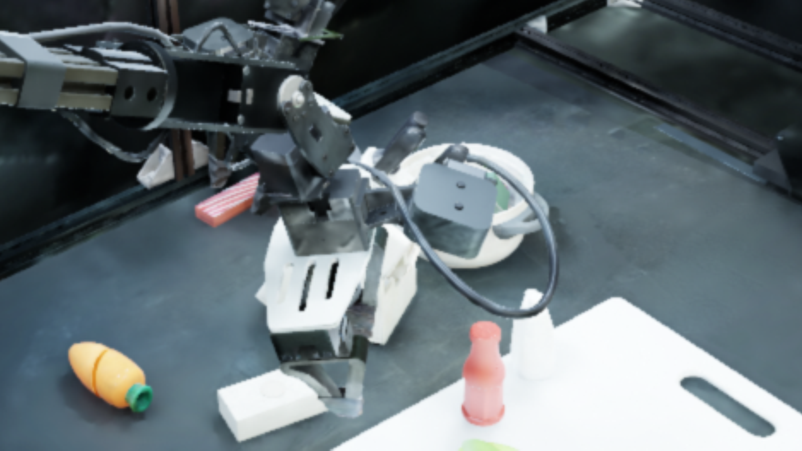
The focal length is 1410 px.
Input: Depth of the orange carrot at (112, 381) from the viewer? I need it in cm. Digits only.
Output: 102.0
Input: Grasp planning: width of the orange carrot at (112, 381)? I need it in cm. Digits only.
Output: 4.7
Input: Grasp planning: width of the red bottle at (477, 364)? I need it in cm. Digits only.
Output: 2.9
